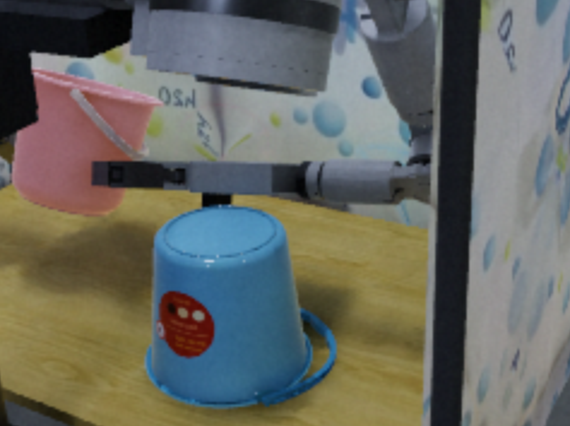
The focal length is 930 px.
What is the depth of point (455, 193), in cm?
58.2
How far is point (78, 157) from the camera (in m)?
1.251
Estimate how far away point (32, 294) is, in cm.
130.0
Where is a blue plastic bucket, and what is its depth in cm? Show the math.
Position in the image: (244, 328)
Edges: (240, 206), (240, 406)
Size in the image = 406 - 206 = 200 px
Physical size ≈ 23.1 cm
Depth = focal length * physical size / size in the image = 930 * 23.1 / 200 = 107.4 cm
